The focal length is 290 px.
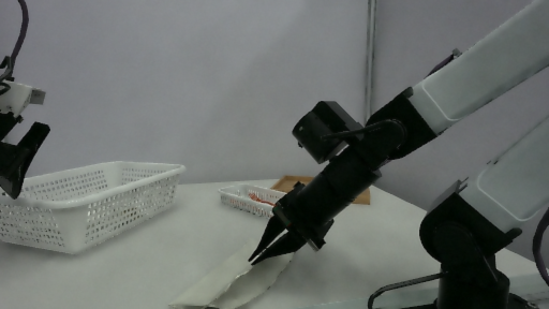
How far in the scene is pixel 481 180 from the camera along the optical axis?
0.283 m

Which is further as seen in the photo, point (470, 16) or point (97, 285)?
point (470, 16)

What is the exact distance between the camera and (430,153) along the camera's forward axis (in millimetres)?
821

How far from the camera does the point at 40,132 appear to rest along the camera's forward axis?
1.488 ft

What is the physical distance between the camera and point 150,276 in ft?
1.494

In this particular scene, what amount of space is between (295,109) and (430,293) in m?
0.747

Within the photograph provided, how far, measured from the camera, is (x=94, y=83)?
3.022 ft

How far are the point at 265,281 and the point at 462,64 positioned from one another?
14.43 inches

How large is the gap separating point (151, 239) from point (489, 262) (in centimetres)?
54.7

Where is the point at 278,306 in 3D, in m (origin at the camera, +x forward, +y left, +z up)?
(0.383, -0.005, -0.198)

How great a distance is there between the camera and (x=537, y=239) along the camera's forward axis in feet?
1.032

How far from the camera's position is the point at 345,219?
0.682 metres

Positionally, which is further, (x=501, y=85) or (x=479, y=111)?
(x=479, y=111)

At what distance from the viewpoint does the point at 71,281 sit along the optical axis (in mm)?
443

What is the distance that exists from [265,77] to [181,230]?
60.3 centimetres

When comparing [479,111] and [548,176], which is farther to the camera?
[479,111]

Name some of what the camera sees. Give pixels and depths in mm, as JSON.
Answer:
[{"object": "small white tray", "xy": [268, 192], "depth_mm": 793}, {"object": "large white basket", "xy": [72, 230], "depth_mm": 498}]

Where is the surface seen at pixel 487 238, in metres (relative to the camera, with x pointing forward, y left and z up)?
(0.282, -0.204, -0.081)
